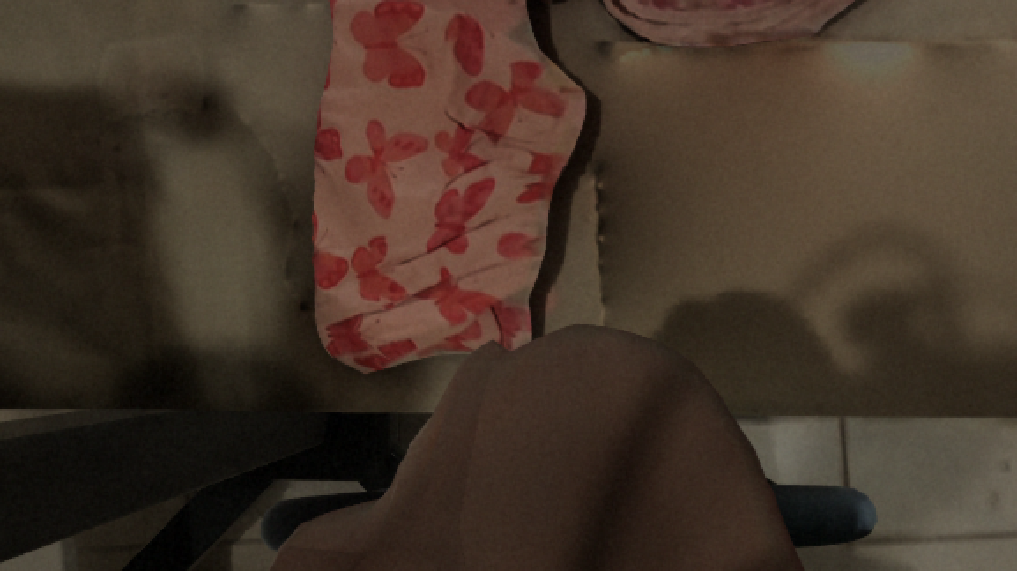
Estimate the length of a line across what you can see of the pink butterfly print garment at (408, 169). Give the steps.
True size ≈ 17.4 cm
Edges: (315, 167), (562, 173)
Size in the image = √((562 - 315)² + (173 - 167)²) = 247 px
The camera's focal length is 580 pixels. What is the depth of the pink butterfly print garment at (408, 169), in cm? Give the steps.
Depth = focal length × true size / size in the image = 580 × 17.4 / 247 = 40.9 cm
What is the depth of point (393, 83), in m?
0.392
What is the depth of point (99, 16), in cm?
45.6
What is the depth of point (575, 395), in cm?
14.5
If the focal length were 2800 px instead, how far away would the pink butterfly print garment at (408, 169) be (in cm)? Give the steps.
Depth = focal length × true size / size in the image = 2800 × 17.4 / 247 = 197.2 cm
